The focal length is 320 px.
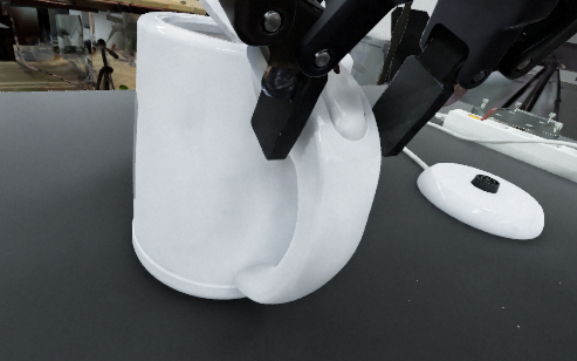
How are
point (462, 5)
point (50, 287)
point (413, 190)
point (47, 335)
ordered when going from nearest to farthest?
point (462, 5) → point (47, 335) → point (50, 287) → point (413, 190)

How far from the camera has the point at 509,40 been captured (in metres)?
0.105

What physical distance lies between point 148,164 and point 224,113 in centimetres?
6.0

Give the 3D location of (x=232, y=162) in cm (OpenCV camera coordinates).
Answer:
(-2.8, -0.9, 15.8)

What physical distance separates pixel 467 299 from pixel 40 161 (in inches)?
15.57

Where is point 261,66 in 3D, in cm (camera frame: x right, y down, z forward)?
(-0.8, -3.1, 8.7)

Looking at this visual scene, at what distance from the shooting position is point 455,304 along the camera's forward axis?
0.849 ft

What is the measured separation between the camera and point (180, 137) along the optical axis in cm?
15.5

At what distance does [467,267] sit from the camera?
0.303 meters

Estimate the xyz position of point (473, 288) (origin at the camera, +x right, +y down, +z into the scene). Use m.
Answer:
(0.150, 0.089, 0.279)

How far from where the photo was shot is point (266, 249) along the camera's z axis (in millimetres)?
195

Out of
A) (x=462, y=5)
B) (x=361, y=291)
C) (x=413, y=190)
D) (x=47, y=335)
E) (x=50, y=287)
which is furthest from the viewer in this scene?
(x=413, y=190)

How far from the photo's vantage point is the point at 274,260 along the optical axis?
0.679 ft

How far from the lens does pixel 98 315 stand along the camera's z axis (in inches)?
6.99

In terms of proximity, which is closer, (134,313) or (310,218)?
(310,218)

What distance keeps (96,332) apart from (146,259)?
0.159ft

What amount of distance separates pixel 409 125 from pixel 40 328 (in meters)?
0.211

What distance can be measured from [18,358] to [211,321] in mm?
98

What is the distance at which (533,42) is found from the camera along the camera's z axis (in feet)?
0.378

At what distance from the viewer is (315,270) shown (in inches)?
5.32

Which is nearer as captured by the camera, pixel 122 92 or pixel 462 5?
pixel 462 5

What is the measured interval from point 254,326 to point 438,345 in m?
0.122
